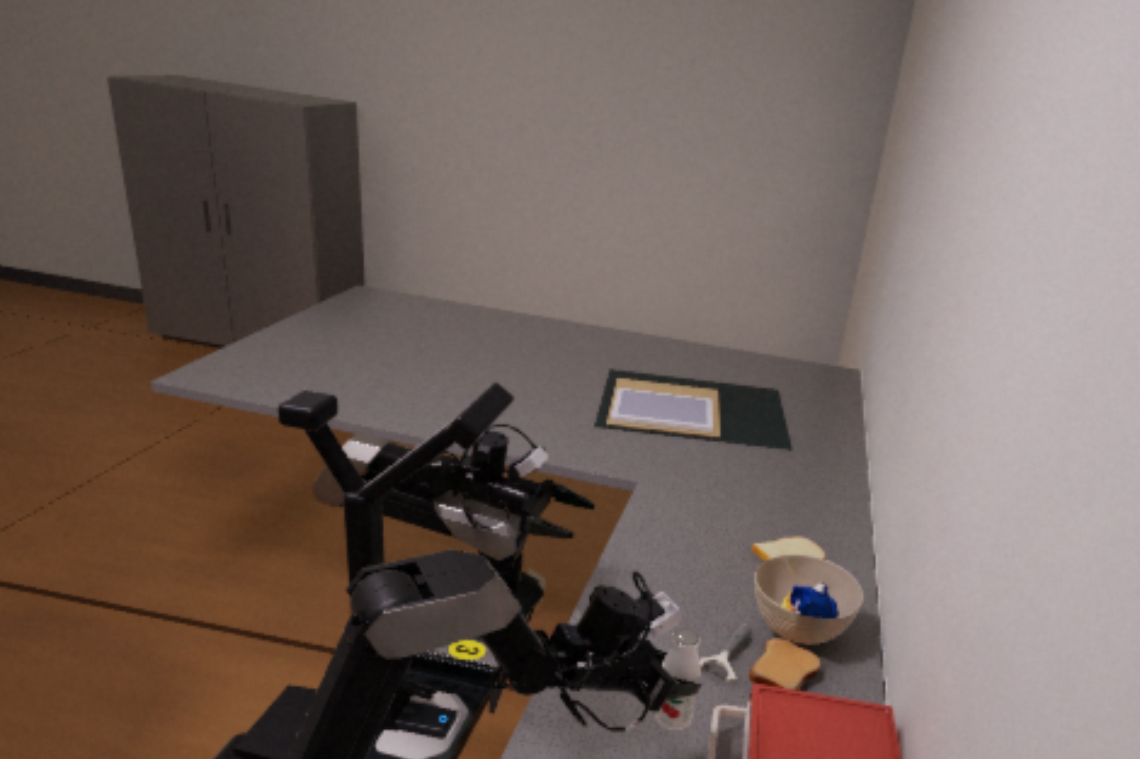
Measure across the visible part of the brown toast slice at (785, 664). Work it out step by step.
Actual span ≈ 10.0 cm
Edges: (759, 659), (819, 671)
Span in the image = √((819 - 759)² + (671 - 659)²) = 61 px
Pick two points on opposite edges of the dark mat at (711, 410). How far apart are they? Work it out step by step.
Actual span ≈ 52.1 cm
Edges: (602, 398), (785, 419)
Span in the image = √((785 - 602)² + (419 - 398)²) = 184 px
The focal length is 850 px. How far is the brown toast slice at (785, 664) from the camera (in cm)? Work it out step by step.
Depth = focal length × actual span / span in the image = 850 × 10.0 / 61 = 139.3 cm
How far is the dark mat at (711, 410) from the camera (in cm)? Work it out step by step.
Depth = focal length × actual span / span in the image = 850 × 52.1 / 184 = 240.7 cm
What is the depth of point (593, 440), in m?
2.12
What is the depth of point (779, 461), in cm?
214.9
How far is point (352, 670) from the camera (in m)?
0.81
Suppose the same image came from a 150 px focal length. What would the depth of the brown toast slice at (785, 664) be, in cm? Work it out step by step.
Depth = focal length × actual span / span in the image = 150 × 10.0 / 61 = 24.6 cm
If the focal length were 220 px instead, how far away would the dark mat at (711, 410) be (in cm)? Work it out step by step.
Depth = focal length × actual span / span in the image = 220 × 52.1 / 184 = 62.3 cm
